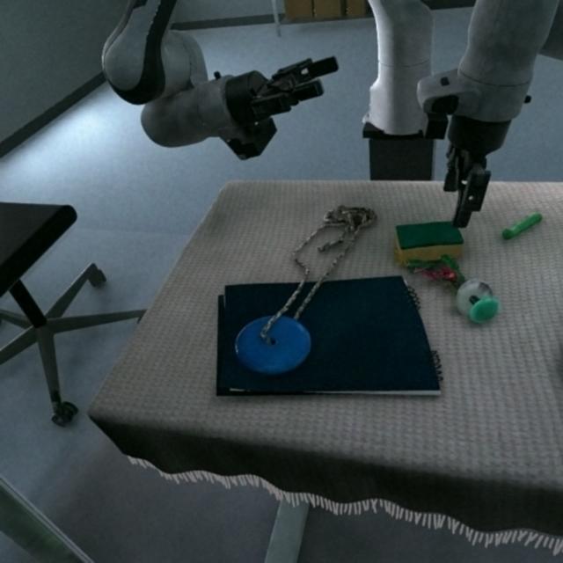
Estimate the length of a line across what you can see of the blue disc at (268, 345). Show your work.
Physical size: about 10.2 cm
Edges: (235, 345), (310, 345)
Apparent size = 310 - 235 = 75 px
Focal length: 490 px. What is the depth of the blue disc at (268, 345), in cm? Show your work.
Depth = focal length * physical size / apparent size = 490 * 10.2 / 75 = 66.6 cm
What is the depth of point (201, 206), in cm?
245.2
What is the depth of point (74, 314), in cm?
197.4
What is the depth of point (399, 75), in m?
1.011
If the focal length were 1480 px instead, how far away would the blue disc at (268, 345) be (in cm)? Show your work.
Depth = focal length * physical size / apparent size = 1480 * 10.2 / 75 = 201.3 cm
